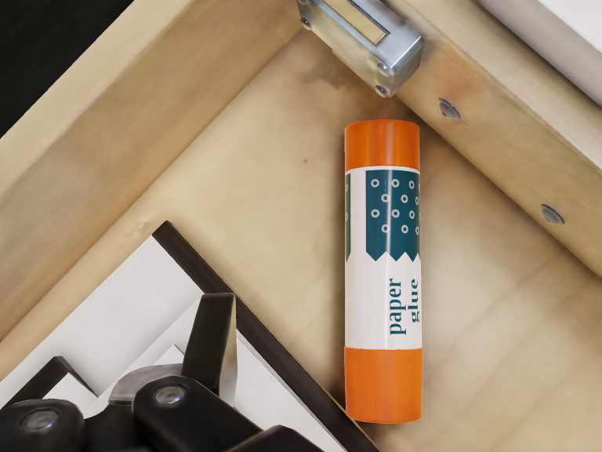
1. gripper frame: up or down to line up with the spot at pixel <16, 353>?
down
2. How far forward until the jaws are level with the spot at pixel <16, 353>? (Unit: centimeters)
about 9 cm
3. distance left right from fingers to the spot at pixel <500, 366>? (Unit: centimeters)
right 5 cm
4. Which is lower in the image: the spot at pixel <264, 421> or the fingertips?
the spot at pixel <264, 421>
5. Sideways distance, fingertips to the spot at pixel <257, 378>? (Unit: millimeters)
left 42 mm
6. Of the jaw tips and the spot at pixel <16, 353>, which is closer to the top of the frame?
the jaw tips
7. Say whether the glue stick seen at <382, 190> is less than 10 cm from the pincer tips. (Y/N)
Y
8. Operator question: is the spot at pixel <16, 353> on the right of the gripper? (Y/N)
N
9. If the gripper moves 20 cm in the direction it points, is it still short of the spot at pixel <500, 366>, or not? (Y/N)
N
